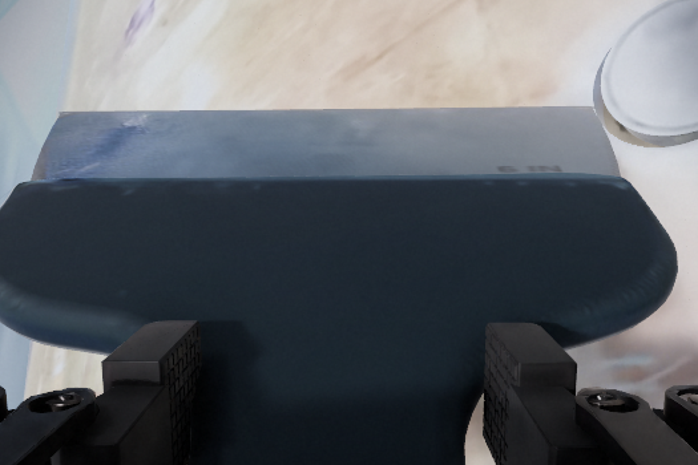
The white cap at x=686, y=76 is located 16.6 cm from the end effector's fingertips.
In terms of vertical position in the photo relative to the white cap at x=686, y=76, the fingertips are further down.
